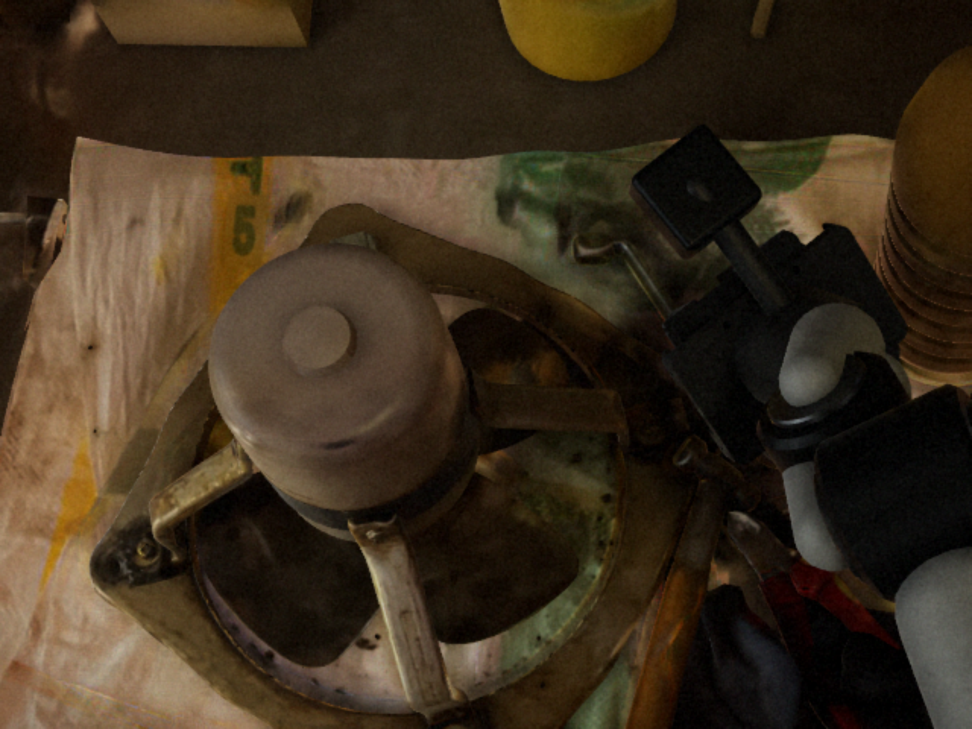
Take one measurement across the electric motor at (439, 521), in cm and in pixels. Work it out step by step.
Physical size: about 28.4 cm
Endpoints: (187, 385), (634, 626)
Size in pixels = sqrt((634 - 187)^2 + (626 - 385)^2) = 508 px
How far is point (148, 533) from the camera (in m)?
0.90
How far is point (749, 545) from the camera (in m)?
0.86
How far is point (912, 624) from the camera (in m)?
0.57
